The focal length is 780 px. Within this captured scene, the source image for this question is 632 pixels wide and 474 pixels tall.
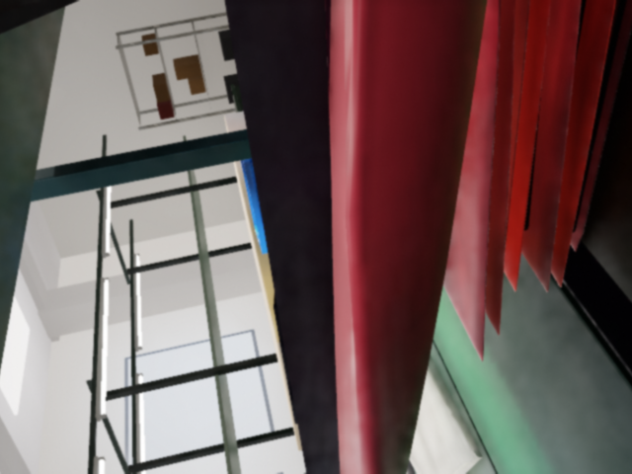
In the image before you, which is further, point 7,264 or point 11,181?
point 11,181

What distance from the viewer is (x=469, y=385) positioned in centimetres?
75.5

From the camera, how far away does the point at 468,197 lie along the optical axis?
15.48 inches

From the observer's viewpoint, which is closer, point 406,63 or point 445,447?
point 406,63

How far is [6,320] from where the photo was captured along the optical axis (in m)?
0.94

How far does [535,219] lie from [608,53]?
97mm

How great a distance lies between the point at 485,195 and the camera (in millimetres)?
368

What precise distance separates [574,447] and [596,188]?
0.20 meters

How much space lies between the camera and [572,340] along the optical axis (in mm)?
481

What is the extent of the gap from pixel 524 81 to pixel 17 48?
113.2 centimetres

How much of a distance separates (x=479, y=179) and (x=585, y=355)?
0.16m

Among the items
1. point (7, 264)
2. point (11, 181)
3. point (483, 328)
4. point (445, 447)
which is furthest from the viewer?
point (11, 181)

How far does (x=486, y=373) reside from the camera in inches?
27.07

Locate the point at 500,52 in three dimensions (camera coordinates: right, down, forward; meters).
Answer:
(0.079, -0.079, 0.335)

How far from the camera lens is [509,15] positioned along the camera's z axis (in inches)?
12.53

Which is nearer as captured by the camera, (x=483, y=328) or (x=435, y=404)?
(x=483, y=328)

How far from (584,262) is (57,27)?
1511 mm

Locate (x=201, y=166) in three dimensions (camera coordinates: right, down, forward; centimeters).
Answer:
(-19.9, -12.3, 135.5)

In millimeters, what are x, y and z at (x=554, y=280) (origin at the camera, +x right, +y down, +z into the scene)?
(150, 28, 491)

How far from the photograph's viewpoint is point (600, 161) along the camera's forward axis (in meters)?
0.40

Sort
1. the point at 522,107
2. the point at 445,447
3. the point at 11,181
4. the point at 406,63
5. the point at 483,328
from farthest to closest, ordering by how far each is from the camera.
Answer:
the point at 11,181
the point at 445,447
the point at 483,328
the point at 522,107
the point at 406,63

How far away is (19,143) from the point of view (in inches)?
46.35
